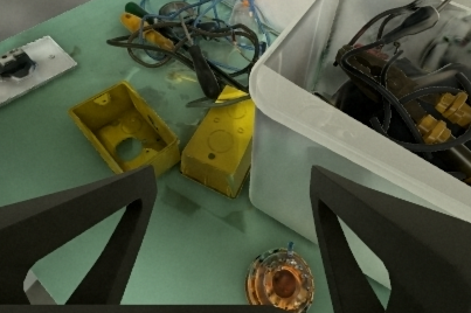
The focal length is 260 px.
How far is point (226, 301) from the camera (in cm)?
23.6
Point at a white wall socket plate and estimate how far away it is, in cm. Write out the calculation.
Location: (6, 84)
Opposite edges: (5, 53), (25, 93)
Apparent size = √((25 − 5)² + (93 − 53)²) = 45 px
Actual size ≈ 5.2 cm
Depth = focal length × actual size / apparent size = 260 × 5.2 / 45 = 30.0 cm
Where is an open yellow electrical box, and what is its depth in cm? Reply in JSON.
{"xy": [111, 124], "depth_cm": 31.7}
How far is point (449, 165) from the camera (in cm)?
18.6
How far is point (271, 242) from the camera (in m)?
0.267
